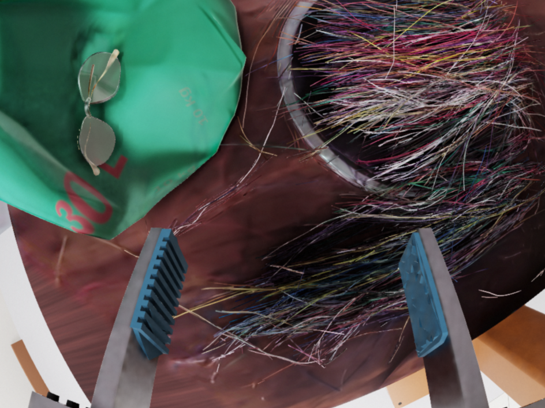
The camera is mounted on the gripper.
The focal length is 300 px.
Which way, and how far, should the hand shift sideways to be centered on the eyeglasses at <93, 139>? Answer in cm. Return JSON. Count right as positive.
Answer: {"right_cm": -19.3}
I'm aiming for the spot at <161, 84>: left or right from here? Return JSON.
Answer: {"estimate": "left"}
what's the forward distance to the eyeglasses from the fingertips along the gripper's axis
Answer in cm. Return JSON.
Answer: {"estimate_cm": 14.6}
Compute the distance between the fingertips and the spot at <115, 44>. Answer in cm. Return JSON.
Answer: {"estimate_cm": 30.2}
